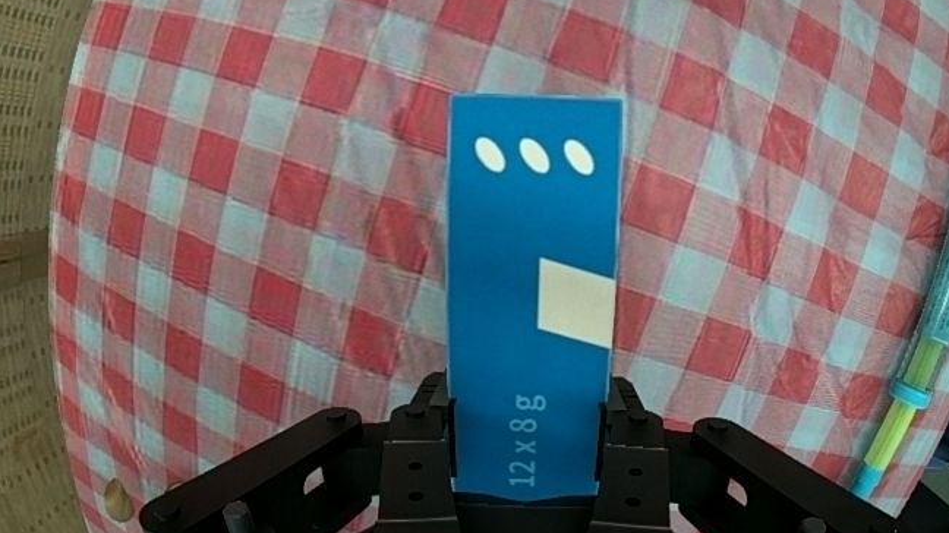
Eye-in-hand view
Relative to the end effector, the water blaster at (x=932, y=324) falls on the right.
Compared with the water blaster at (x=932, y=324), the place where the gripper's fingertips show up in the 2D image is lower.
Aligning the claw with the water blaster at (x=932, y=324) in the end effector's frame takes 9.8in to the right and 0.5in down.
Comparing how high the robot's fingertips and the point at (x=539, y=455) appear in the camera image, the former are higher.
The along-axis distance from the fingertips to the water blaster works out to 3.1in.
